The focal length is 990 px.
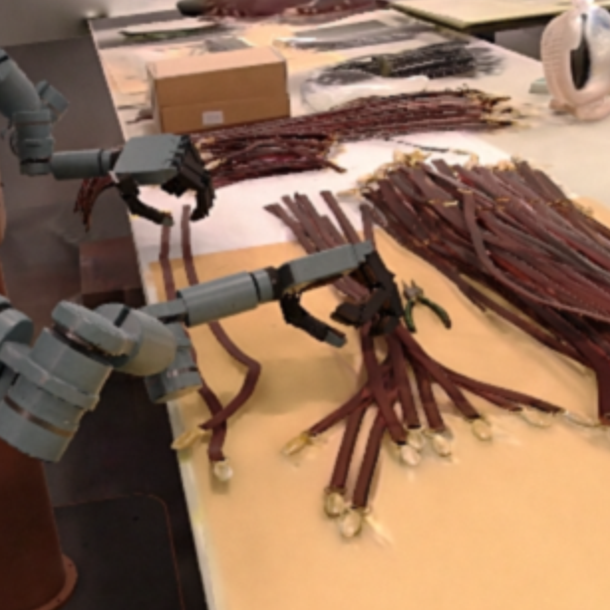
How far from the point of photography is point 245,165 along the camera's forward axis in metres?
2.161

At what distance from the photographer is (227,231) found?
5.900ft

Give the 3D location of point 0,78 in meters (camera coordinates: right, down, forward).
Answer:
(-0.530, -0.397, 1.693)

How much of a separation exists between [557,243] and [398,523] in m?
0.654

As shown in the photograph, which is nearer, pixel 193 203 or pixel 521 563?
pixel 521 563

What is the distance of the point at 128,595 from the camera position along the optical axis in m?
1.583

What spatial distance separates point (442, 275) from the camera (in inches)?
60.29

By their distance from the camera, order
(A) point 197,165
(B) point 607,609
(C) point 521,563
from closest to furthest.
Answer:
(B) point 607,609, (C) point 521,563, (A) point 197,165

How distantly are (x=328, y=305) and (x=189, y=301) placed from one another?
0.359m

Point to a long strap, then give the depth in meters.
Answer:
[386,412], 1.146 meters

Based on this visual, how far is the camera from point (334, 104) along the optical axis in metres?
2.576

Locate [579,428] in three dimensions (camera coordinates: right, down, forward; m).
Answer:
(0.295, 0.134, 1.106)

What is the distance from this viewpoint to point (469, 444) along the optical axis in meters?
1.089

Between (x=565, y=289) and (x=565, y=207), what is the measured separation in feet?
1.424

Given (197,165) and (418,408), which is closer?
(418,408)

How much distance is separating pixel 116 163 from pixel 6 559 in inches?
26.07

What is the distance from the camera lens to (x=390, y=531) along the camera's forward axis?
0.954 m

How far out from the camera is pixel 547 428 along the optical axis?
1109 millimetres

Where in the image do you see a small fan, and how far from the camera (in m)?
(595, 58), 2.242 m
